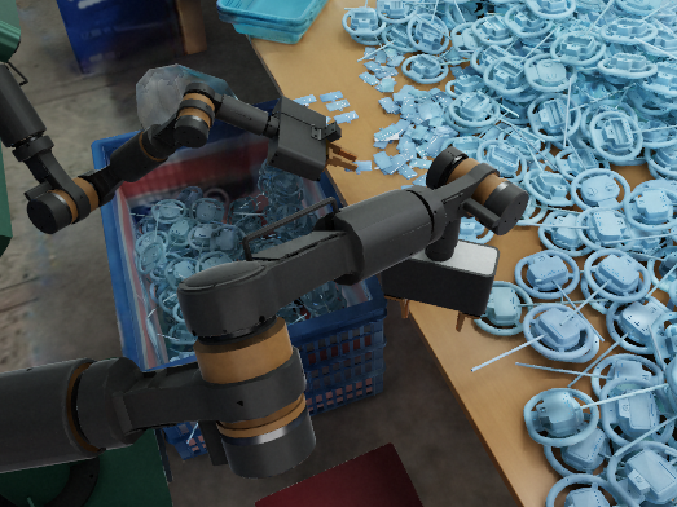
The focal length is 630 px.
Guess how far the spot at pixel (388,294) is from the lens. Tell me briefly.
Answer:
Estimated at 0.82 metres.
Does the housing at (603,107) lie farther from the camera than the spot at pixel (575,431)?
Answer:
Yes
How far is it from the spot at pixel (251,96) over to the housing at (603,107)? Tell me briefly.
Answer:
It comes to 1.75 metres.
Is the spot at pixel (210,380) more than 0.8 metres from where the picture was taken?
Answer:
No
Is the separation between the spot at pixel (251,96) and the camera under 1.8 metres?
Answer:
No
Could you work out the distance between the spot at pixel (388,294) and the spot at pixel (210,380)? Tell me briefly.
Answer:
About 0.42 metres apart.
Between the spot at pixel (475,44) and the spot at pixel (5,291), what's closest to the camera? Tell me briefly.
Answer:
The spot at pixel (475,44) is closer to the camera.
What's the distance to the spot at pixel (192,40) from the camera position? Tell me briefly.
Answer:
2.83 metres, roughly.
